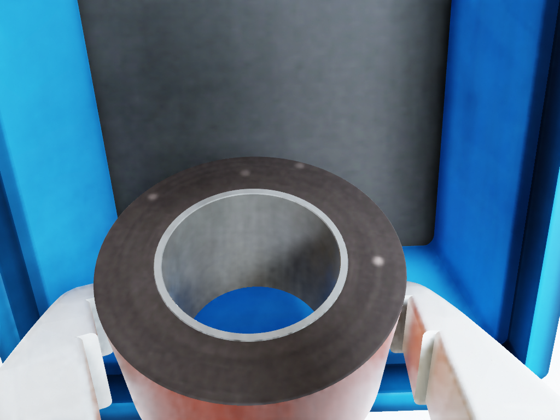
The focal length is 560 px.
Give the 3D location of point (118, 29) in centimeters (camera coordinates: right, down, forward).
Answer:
(-3.9, -4.4, 13.7)

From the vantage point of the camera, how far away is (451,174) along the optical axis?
144 mm

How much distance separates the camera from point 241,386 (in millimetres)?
67

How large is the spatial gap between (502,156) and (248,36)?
0.216ft

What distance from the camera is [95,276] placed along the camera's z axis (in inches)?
3.10

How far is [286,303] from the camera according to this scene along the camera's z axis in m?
0.14

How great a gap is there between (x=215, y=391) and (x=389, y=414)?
0.466 ft

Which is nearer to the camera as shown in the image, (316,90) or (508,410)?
(508,410)

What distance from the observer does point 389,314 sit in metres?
0.07

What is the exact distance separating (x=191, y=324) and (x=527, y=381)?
0.04m

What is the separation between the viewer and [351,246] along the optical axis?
8.3 centimetres

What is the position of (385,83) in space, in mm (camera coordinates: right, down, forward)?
(27, -32, 143)

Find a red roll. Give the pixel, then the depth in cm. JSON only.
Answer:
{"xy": [360, 305], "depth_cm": 7.5}

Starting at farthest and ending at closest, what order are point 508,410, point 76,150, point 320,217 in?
point 76,150
point 320,217
point 508,410

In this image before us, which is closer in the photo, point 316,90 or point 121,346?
point 121,346

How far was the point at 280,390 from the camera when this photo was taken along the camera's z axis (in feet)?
0.22

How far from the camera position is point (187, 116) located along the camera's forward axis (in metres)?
0.15

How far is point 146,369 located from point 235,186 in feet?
0.11
